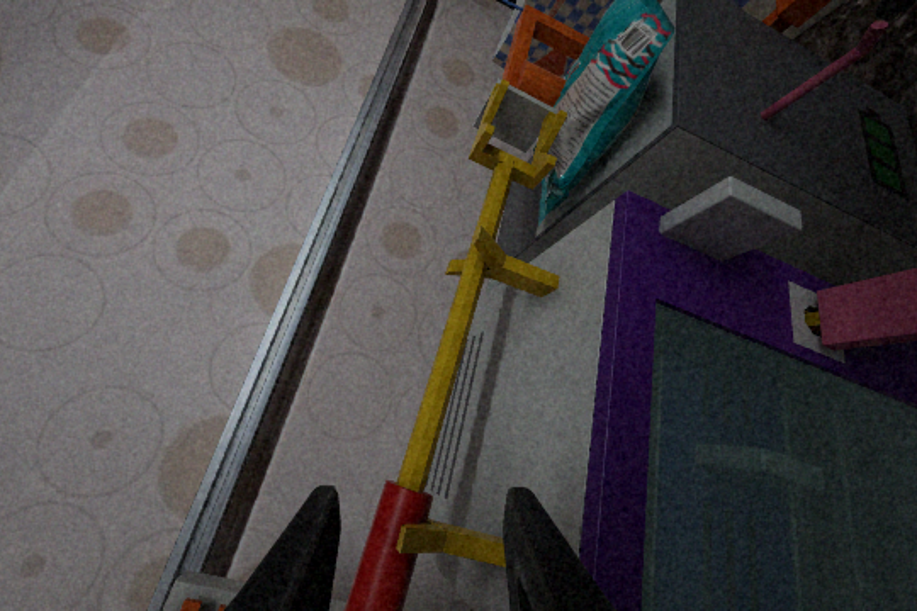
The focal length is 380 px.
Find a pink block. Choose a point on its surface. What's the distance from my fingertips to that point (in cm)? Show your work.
Where the fingertips would meet: pixel (422, 512), depth ≈ 9.2 cm
Pink block: pixel (853, 309), depth ≈ 16.7 cm
Forward = object depth - fingertip depth = 16.7 - 9.2 = 7.5 cm
Right of the fingertips ≈ 18.9 cm
Down from the fingertips ≈ -4.8 cm
Distance = √(forward² + right² + down²) = √(7.5² + 18.9² + (-4.8)²) = 20.9 cm
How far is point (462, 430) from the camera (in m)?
0.26
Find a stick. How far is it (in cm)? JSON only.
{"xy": [391, 582], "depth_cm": 14.0}
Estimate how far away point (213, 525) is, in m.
0.36
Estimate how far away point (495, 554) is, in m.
0.15
